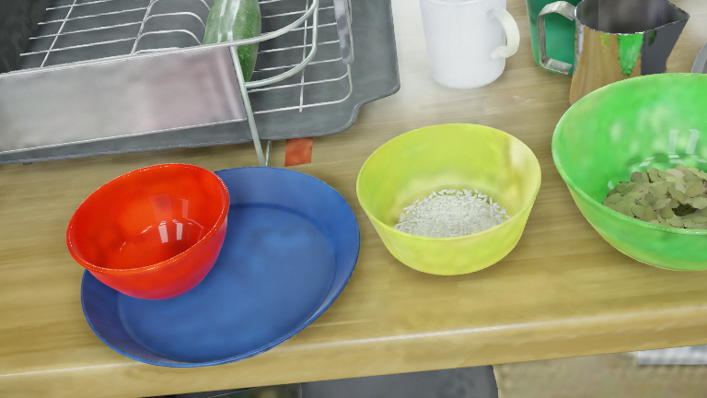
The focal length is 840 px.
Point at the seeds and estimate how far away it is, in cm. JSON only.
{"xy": [640, 184], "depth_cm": 55.4}
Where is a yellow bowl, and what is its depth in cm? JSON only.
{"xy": [495, 149], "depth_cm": 57.9}
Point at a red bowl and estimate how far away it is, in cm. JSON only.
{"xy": [181, 228], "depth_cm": 59.9}
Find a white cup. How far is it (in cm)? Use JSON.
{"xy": [476, 57], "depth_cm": 68.1}
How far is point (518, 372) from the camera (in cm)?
106.6
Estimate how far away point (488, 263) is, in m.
0.53
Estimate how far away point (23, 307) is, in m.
0.58
